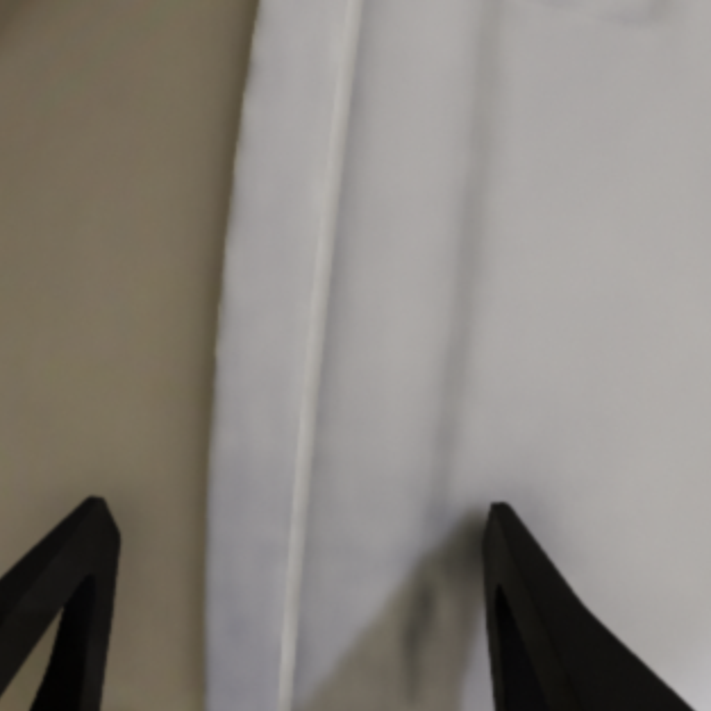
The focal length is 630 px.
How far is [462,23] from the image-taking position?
0.361 feet

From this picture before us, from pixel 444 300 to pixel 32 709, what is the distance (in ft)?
0.363

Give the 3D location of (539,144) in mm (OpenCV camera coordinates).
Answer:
(35, -40, 112)

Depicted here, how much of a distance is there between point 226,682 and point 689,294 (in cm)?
12.4

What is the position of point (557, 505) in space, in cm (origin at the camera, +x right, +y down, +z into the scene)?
(4.1, 3.0, 12.1)

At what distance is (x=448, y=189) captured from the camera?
0.374 ft

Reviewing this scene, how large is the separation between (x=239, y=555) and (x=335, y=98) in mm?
83

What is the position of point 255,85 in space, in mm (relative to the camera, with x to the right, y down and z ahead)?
(-17, -47, 101)

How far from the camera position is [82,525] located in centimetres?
10.3

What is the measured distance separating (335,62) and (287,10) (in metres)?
0.013

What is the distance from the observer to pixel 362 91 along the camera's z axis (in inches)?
4.35

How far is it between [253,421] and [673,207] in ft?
0.305

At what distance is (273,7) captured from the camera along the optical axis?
0.324ft

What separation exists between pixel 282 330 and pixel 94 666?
0.242 ft

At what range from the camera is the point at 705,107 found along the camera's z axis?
113 millimetres

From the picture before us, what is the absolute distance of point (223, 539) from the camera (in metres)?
0.110

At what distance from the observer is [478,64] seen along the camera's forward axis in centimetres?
11.1

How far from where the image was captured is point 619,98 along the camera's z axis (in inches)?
4.39
